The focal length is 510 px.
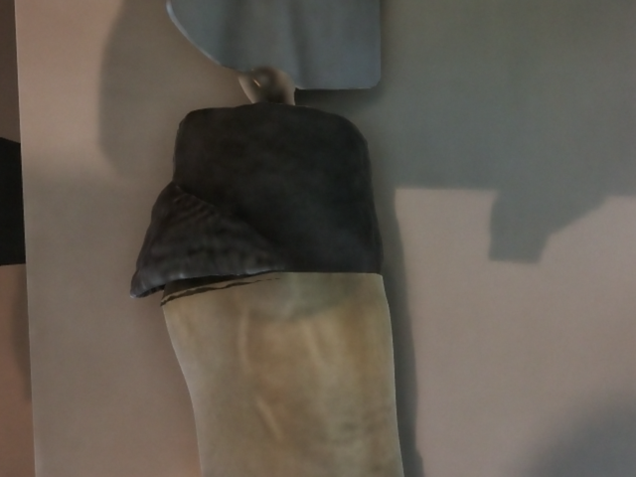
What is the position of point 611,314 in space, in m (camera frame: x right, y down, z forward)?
(0.093, 0.024, 0.162)

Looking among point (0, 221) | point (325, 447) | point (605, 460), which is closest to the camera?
point (325, 447)

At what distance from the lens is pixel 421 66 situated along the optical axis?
0.533 ft

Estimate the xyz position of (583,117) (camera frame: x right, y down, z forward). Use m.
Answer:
(0.084, -0.038, 0.162)

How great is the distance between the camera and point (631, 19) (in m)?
0.162

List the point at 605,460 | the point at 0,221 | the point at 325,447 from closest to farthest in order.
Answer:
the point at 325,447 → the point at 605,460 → the point at 0,221

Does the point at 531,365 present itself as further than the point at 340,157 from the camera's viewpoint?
Yes

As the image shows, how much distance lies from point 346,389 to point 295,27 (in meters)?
0.103

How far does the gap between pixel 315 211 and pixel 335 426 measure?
0.046m

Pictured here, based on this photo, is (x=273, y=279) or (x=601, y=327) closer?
(x=273, y=279)

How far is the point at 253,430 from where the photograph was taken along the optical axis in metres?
0.108

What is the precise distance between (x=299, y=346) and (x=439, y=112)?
0.093 meters

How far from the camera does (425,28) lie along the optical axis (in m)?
0.163

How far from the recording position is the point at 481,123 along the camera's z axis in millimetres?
162

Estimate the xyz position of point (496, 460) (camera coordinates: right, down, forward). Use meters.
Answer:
(0.056, 0.070, 0.162)

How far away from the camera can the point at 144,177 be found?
0.536ft

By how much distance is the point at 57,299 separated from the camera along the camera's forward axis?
0.536ft

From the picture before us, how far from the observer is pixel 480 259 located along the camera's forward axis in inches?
6.38

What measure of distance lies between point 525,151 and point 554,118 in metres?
0.014

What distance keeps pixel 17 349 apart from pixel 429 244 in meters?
0.979

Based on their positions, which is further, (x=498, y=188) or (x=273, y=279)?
(x=498, y=188)

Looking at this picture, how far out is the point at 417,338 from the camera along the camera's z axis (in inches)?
6.38

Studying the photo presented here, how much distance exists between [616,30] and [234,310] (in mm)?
148
